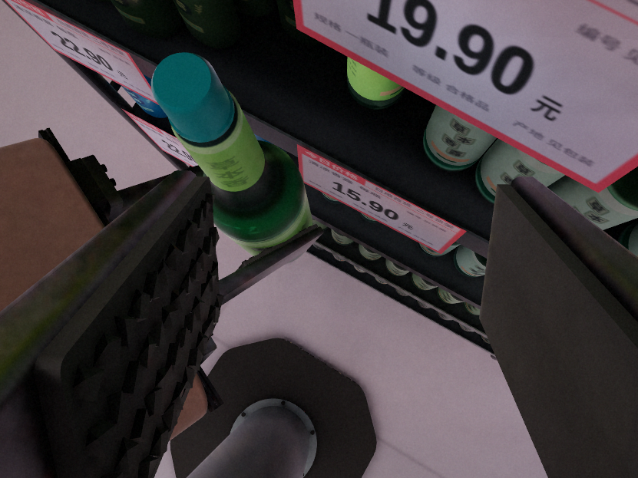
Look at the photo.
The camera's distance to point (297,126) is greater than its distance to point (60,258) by 22.4 cm.
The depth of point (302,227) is 29.7 cm.
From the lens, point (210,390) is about 23.8 cm away.
